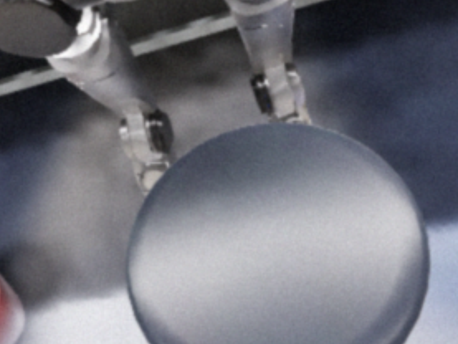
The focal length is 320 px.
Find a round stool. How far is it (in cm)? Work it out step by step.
Location: (275, 275)
Edge pixels: (125, 266), (431, 266)
Size in the image = 431 - 125 = 306 px
Real size: about 31.5 cm
Distance = focal length * real size / size in the image = 320 * 31.5 / 306 = 32.9 cm
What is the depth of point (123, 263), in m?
0.843
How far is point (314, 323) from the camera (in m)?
0.284
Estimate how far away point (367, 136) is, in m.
0.906
